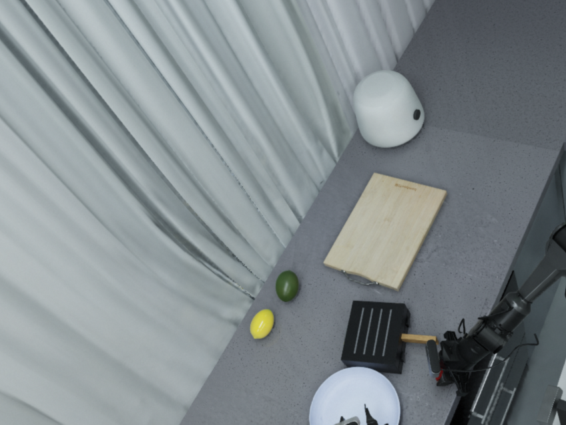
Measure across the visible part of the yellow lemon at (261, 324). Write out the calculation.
Actual size ≈ 7.2 cm
Endpoints: (261, 310), (261, 337)
Apparent size = 337 - 310 = 27 px
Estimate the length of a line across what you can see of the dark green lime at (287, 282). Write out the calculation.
Actual size ≈ 8.6 cm
Endpoints: (287, 269), (287, 301)
Apparent size = 301 - 269 = 32 px
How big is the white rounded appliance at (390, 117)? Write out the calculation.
Actual size ≈ 22.9 cm
Endpoints: (369, 74), (403, 143)
Apparent size = √((403 - 369)² + (143 - 74)²) = 77 px
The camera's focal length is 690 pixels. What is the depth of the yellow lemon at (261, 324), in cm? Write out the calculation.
Depth = focal length × actual size / apparent size = 690 × 7.2 / 27 = 184.0 cm
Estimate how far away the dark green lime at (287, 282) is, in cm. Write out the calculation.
Depth = focal length × actual size / apparent size = 690 × 8.6 / 32 = 185.4 cm
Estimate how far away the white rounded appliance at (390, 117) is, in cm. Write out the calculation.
Depth = focal length × actual size / apparent size = 690 × 22.9 / 77 = 205.2 cm
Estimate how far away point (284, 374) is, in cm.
175.2
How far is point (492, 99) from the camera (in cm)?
206.8
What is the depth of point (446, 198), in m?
1.908
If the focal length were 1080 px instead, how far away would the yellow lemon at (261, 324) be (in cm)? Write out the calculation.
Depth = focal length × actual size / apparent size = 1080 × 7.2 / 27 = 288.0 cm
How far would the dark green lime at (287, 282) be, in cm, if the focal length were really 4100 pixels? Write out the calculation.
Depth = focal length × actual size / apparent size = 4100 × 8.6 / 32 = 1101.9 cm
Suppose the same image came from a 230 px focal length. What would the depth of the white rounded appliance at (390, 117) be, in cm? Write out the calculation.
Depth = focal length × actual size / apparent size = 230 × 22.9 / 77 = 68.4 cm
